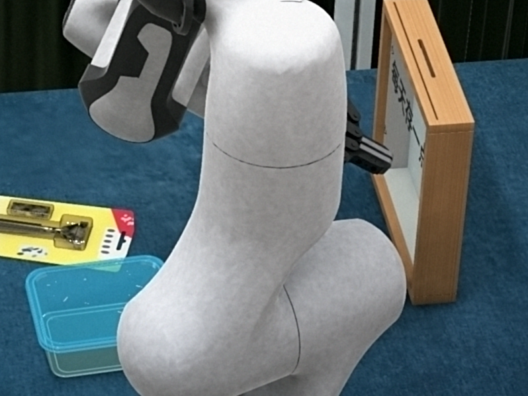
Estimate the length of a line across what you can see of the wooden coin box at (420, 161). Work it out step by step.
True span ≈ 29.8 cm
Opposite edges: (410, 299), (432, 13)
Apparent span = √((432 − 410)² + (299 − 13)²) = 287 px
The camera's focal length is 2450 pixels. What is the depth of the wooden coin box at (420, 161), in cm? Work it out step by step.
Distance from the camera = focal length × true span / apparent span = 2450 × 29.8 / 287 = 254.4 cm
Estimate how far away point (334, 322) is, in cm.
198.3
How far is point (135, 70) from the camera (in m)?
2.141
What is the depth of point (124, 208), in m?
2.657
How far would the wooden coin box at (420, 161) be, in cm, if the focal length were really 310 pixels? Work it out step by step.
Distance from the camera = focal length × true span / apparent span = 310 × 29.8 / 287 = 32.2 cm
